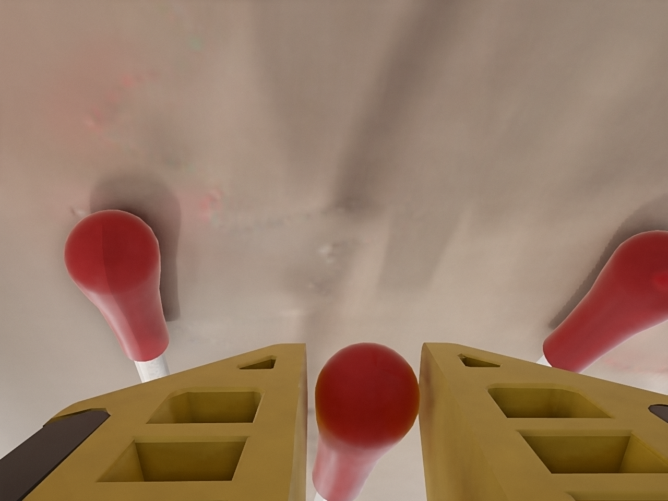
Between the red rubber bulb at (348, 385) and the point at (230, 343), the one lying at greater depth is the point at (230, 343).
The distance between the lens and the point at (70, 3) is 6.8 cm.
From the lens, the point at (87, 335) is about 12.7 cm away.
Straight-line distance, the point at (230, 343) to the red rubber bulb at (348, 385): 6.4 cm.
The point at (100, 266) is at a depth of 8.5 cm.
The distance from the camera to the point at (42, 132) is 8.3 cm.
A string stretched from the point at (42, 132) to the point at (70, 3) would measure 2.3 cm.
